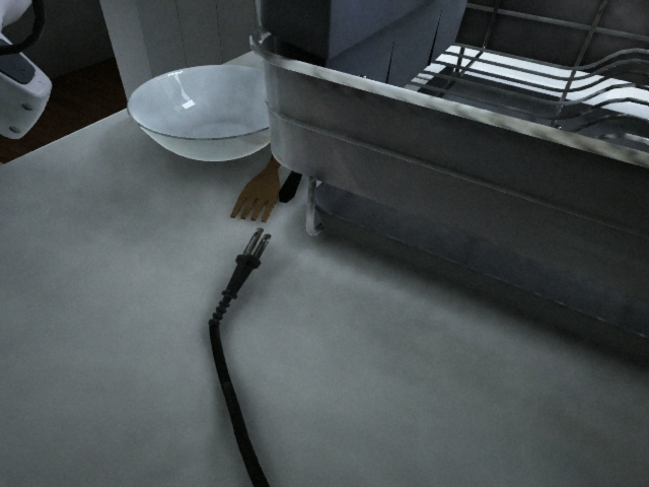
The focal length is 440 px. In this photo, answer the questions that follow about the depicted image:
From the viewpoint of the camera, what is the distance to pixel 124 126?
0.405 m

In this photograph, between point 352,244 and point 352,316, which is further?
point 352,244

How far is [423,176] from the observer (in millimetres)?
222

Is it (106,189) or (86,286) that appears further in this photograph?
(106,189)

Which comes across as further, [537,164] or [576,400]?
[576,400]

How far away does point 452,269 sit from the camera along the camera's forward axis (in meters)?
0.255

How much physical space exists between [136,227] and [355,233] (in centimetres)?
15.2

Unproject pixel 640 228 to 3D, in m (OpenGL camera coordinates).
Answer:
(0.132, 0.006, -0.182)

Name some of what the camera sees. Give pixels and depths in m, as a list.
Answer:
- power cord [244,268]: 0.246 m
- dish rack [523,180]: 0.196 m
- black-handled utensil [289,185]: 0.341 m
- white bowl [223,109]: 0.415 m
- wooden fork [269,182]: 0.344 m

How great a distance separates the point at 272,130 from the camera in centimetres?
26.6

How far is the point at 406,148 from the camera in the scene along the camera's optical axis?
0.714 ft

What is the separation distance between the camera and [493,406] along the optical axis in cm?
21.6

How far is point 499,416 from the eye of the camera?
0.696 feet

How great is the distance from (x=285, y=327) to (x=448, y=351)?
91 millimetres

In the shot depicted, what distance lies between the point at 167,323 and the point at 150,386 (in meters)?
0.038

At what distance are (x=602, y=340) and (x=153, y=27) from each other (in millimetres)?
1919

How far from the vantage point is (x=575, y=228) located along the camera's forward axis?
0.646 feet

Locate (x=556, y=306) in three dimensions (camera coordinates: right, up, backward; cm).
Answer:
(12.4, -3.4, -23.2)
